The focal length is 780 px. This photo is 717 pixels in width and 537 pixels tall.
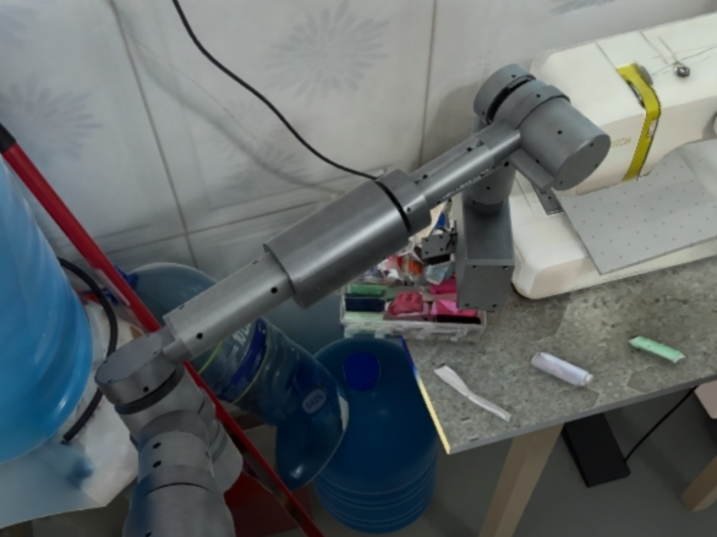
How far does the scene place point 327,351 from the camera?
1300mm

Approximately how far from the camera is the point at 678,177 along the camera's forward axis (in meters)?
0.98

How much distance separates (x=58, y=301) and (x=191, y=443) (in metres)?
0.36

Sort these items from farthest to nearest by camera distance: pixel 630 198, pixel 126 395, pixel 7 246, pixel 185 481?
pixel 630 198 → pixel 7 246 → pixel 126 395 → pixel 185 481

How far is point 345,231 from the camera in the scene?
0.56m

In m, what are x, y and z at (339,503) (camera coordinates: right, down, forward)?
(-0.036, 0.427, 1.429)

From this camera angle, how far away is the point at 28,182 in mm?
796

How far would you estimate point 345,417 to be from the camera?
1.21 meters

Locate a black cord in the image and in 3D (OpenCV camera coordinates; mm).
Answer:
(350, 170), at (-10, -115, 922)

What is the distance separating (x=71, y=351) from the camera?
82.5 cm

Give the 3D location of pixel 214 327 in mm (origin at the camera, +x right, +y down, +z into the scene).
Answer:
(-103, 42, 550)

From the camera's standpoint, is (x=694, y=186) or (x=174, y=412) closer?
(x=174, y=412)

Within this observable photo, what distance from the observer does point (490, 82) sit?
628mm

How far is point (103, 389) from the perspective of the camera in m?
0.53

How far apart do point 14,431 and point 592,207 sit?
0.70m

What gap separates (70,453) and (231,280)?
0.41 m

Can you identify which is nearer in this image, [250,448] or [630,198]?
[630,198]

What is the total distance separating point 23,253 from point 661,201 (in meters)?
0.71
